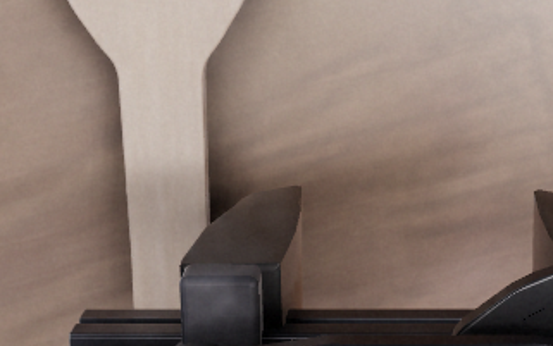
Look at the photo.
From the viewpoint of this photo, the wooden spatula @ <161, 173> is 9.8 inches away.
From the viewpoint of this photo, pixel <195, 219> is 9.9 inches away.
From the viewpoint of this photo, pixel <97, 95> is 10.0 inches away.
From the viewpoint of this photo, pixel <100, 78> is 10.0 inches away.
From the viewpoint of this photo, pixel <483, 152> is 10.0 inches away.
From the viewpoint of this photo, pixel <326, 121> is 10.0 inches away.
